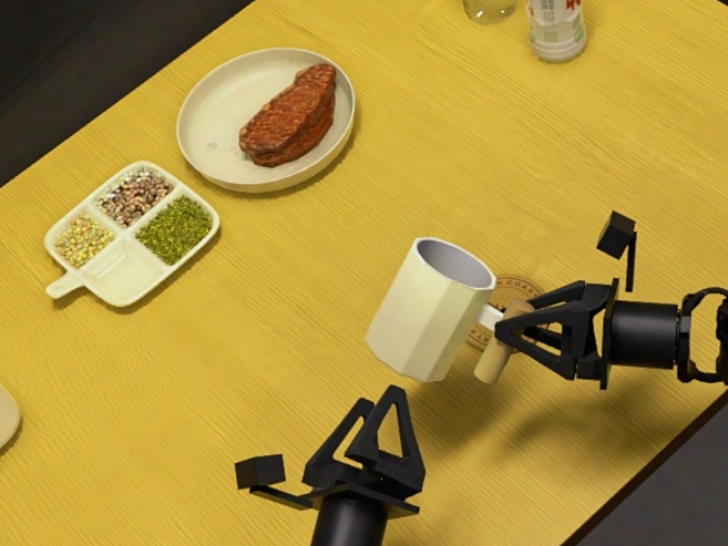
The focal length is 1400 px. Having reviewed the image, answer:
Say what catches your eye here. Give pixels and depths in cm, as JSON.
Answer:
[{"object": "reddish-brown steak", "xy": [263, 133], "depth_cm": 160.9}, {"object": "mug", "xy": [416, 316], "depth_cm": 122.2}, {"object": "white juice bottle", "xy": [562, 35], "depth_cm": 159.8}, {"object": "white sectioned dish", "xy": [115, 275], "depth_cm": 156.8}, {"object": "round plate", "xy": [264, 78], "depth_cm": 170.3}]

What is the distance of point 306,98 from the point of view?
162.5 centimetres

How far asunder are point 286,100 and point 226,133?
86 mm

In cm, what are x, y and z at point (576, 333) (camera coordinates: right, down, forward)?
(18.0, 5.1, 118.2)

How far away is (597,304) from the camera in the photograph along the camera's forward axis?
119.8 cm

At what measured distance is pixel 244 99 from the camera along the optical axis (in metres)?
1.691

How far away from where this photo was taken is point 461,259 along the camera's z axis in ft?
4.189

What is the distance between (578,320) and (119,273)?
599 millimetres

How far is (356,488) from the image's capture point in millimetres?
1098

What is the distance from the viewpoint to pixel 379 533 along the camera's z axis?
1.128m

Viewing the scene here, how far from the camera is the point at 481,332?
1424mm

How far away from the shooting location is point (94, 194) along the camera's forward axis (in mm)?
1625

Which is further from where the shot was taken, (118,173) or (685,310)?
(118,173)

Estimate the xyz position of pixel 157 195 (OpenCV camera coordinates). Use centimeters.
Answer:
(-23.4, -8.8, 160.9)

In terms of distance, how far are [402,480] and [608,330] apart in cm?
21.2

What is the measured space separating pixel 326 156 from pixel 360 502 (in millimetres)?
550

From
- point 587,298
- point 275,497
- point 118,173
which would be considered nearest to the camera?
point 275,497

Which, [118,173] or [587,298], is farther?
[118,173]
